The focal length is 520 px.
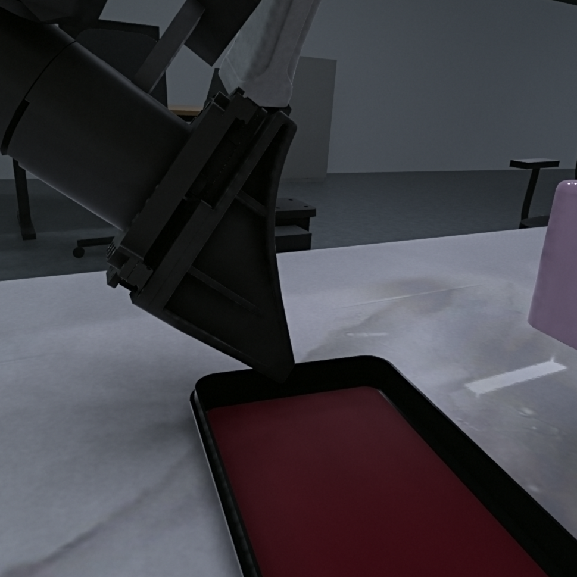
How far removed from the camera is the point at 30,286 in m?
0.391

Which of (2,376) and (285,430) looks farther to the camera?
(2,376)

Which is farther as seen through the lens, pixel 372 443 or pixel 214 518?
pixel 372 443

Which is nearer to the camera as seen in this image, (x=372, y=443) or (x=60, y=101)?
(x=60, y=101)

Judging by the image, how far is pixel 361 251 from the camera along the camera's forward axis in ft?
1.760

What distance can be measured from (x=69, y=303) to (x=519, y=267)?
0.418 m

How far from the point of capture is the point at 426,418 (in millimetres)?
247

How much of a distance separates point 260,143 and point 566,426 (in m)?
0.209

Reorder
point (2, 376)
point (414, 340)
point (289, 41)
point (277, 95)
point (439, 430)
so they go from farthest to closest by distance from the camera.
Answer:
1. point (277, 95)
2. point (289, 41)
3. point (414, 340)
4. point (2, 376)
5. point (439, 430)

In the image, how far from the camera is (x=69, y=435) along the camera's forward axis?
0.234 m

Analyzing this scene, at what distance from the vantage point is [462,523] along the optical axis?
0.647 ft

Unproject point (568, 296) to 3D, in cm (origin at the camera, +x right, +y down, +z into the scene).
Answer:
(11.0, 0.3, 20.3)

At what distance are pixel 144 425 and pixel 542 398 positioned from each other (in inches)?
8.45

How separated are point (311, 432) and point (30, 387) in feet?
0.482

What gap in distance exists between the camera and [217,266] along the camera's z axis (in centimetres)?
23.0

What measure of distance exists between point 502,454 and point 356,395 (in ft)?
0.245

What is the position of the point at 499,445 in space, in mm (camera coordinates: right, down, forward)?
(101, 75, 247)

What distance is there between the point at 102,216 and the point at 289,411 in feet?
0.420

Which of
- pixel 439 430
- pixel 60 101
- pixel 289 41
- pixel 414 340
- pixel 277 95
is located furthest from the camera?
pixel 277 95

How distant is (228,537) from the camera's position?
18.7 centimetres

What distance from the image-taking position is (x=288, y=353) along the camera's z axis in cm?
25.1

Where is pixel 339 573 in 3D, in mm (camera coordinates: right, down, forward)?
(17, 95, 173)

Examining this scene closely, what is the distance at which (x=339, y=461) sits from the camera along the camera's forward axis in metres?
0.226
